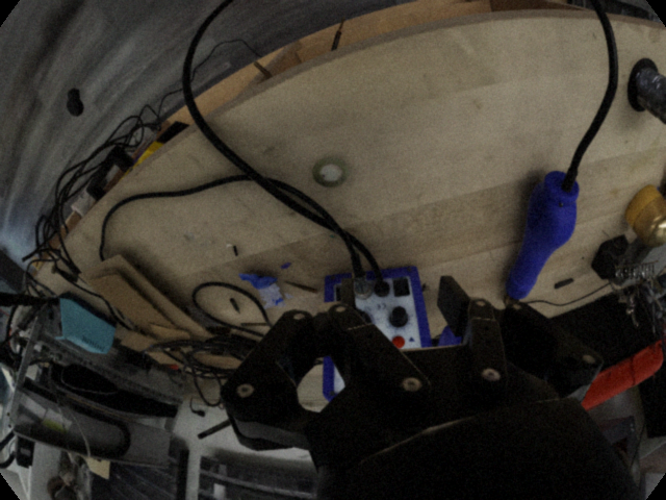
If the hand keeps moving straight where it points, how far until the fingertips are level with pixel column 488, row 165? 0.049 m
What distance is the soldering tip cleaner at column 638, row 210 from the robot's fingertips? 0.337 m
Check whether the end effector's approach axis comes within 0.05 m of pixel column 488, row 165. no
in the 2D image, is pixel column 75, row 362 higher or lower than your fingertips lower
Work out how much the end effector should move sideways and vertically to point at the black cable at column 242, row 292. left: 0.159 m, down: 0.073 m
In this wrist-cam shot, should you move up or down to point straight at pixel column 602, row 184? up
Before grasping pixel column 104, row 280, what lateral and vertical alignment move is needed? left: 0.322 m, down: 0.037 m
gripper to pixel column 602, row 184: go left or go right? right
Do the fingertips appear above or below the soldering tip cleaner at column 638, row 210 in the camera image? below
